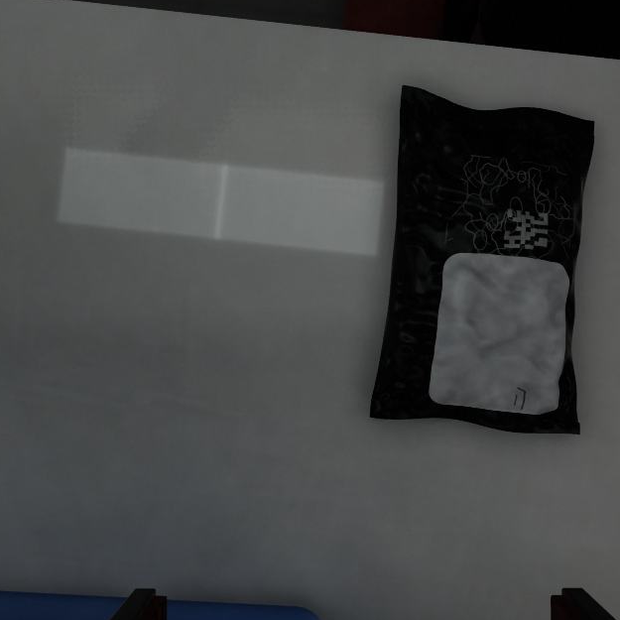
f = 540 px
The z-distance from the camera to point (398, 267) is 21 cm.
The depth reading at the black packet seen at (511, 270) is 20 cm.
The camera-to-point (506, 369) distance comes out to 20 cm.
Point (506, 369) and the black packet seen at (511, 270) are 4 cm apart.
